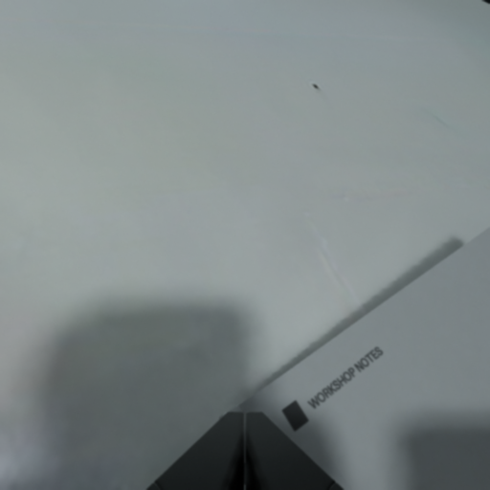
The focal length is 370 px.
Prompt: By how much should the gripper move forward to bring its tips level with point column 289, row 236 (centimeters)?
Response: 9.8

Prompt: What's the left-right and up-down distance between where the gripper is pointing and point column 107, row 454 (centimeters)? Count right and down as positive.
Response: [-4.1, +1.9]

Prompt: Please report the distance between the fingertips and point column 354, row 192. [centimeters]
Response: 16.1

